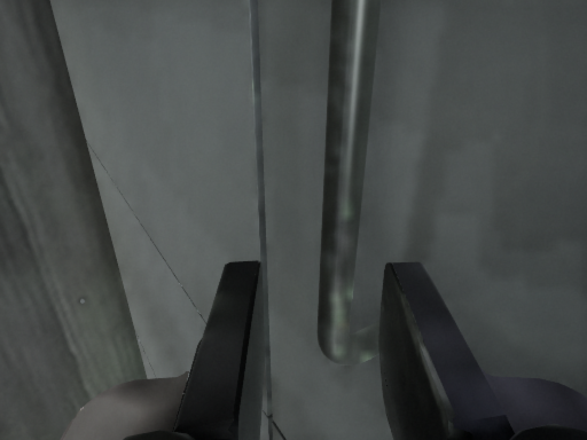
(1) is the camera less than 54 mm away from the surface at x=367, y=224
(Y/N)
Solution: N.
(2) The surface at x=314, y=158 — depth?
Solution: 137 mm.
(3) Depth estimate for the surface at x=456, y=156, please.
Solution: 91 mm.
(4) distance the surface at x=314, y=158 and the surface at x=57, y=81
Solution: 709 mm.
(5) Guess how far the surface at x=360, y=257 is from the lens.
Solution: 131 mm.
